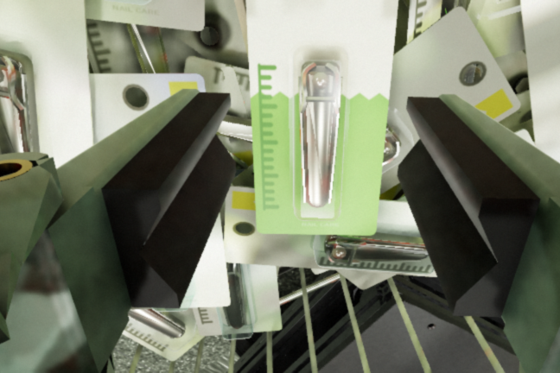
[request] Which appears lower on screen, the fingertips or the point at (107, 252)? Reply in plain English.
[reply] In the photo, the point at (107, 252) appears lower than the fingertips.
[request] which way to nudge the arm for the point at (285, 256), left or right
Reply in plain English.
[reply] In this image, the point at (285, 256) sits on the gripper's left.
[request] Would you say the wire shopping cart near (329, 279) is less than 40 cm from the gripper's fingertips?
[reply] Yes.
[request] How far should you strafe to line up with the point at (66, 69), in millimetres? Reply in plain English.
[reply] The left/right gap between the gripper fingers and the point at (66, 69) measures 88 mm to the left.
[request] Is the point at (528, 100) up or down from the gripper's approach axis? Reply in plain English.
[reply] To aim directly at the point at (528, 100), the end effector must shift, in its own frame, down.
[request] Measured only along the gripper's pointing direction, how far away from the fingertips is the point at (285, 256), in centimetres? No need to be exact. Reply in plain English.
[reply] In the gripper's forward direction, the gap from the tips to the point at (285, 256) measures 6 cm.
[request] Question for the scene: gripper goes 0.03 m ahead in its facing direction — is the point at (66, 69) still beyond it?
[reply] Yes.
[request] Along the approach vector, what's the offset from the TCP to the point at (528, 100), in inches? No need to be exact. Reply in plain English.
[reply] In the pointing direction, the distance still to close between the jaws and the point at (528, 100) is 4 in.
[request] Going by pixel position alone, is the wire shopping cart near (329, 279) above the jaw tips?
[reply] No.
